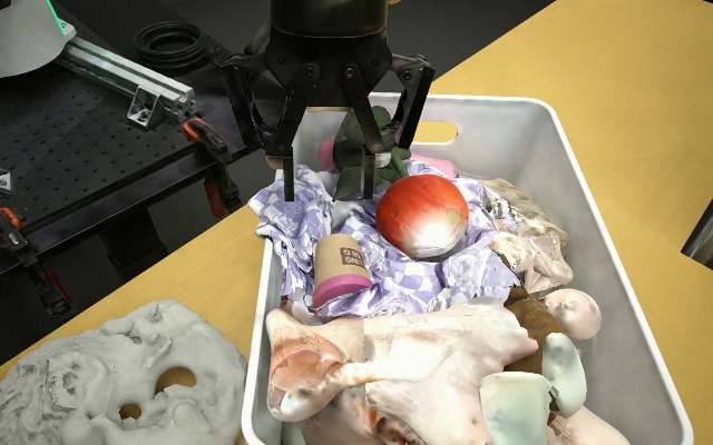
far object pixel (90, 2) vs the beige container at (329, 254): pixel (90, 2)
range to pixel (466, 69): 89.4cm
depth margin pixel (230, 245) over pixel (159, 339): 14.3cm
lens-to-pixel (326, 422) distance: 37.7cm
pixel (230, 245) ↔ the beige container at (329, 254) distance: 24.7cm
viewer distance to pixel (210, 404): 45.1cm
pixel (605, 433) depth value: 33.9cm
